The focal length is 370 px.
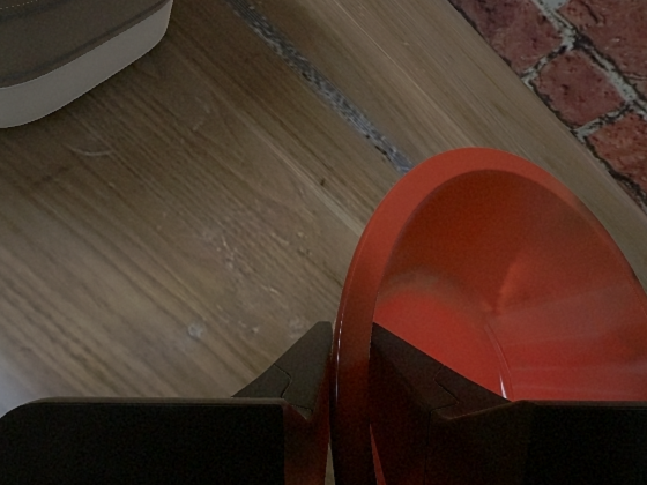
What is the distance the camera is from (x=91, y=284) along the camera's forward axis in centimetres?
16.6

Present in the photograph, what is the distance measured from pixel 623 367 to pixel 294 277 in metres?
0.15

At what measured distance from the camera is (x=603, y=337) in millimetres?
163

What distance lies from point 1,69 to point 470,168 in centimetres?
17.8

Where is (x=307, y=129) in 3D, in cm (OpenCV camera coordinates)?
(-1.1, -8.0, 26.3)

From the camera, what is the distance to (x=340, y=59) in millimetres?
308

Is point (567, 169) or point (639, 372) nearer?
point (639, 372)

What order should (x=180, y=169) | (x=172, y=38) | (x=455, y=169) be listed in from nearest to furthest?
(x=455, y=169) → (x=180, y=169) → (x=172, y=38)

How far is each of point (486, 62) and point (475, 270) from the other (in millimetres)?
352

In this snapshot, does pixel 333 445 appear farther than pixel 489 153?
No

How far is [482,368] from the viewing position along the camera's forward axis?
0.18 m

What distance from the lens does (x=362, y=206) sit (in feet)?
0.86

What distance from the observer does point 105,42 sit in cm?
17.8

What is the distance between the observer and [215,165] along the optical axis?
21.8cm

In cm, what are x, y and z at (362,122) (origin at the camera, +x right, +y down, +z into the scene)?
(3.0, -9.4, 29.2)

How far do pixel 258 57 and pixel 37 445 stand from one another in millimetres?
279

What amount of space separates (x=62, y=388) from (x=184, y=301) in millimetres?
59

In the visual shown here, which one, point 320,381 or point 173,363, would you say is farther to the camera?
point 173,363

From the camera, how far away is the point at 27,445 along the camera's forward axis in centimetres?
3.4

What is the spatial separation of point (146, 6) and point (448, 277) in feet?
0.66

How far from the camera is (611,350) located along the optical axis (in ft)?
0.53

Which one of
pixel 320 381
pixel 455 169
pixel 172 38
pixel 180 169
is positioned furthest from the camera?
pixel 172 38

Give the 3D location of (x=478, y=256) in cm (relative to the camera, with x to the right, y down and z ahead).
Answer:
(6.9, 0.6, 16.8)
